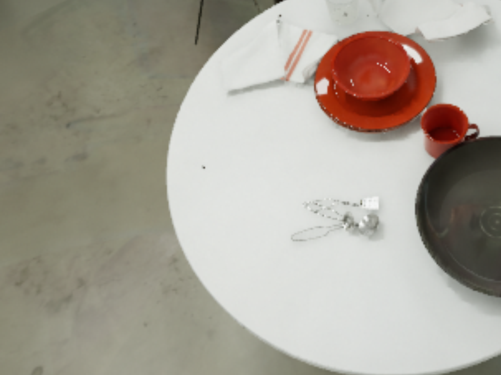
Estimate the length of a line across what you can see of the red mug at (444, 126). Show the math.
Real size ~ 9.5 cm
Endpoints: (423, 137), (467, 115)
Apparent size = sqrt((467 - 423)**2 + (137 - 115)**2) = 49 px
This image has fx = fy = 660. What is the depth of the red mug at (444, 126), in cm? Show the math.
Distance from the camera = focal length * real size / apparent size = 660 * 9.5 / 49 = 128.0 cm
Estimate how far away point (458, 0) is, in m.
1.55
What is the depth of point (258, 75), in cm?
145.7
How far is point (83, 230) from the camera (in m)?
2.12
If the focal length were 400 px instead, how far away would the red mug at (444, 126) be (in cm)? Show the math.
Distance from the camera = focal length * real size / apparent size = 400 * 9.5 / 49 = 77.6 cm
